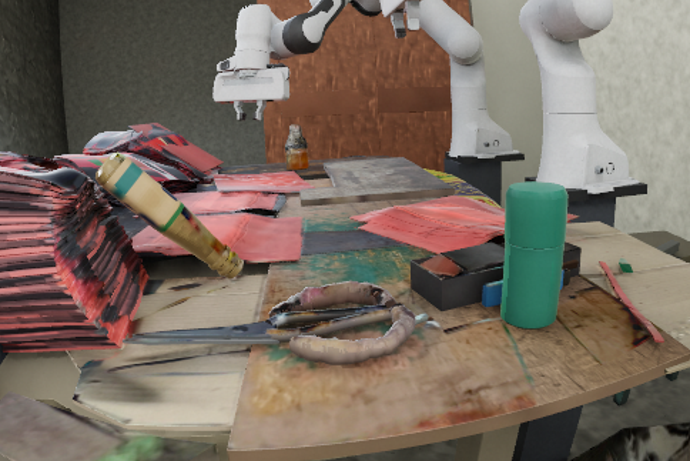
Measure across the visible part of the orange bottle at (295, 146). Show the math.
Actual size ≈ 11.6 cm
Edge pixels: (294, 127), (297, 169)
Apparent size = √((297 − 294)² + (169 − 127)²) = 42 px
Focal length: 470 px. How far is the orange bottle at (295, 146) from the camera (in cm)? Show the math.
Depth = focal length × actual size ÷ apparent size = 470 × 11.6 ÷ 42 = 129.8 cm
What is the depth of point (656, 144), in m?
1.671
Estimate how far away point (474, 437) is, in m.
0.414
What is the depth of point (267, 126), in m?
2.392
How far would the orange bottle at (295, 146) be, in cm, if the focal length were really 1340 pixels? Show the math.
Depth = focal length × actual size ÷ apparent size = 1340 × 11.6 ÷ 42 = 370.1 cm
